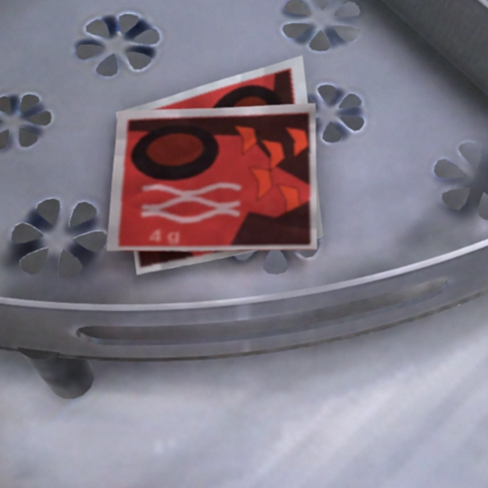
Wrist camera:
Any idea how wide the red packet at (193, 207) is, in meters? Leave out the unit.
0.059
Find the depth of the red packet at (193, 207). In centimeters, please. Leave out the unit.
23.7
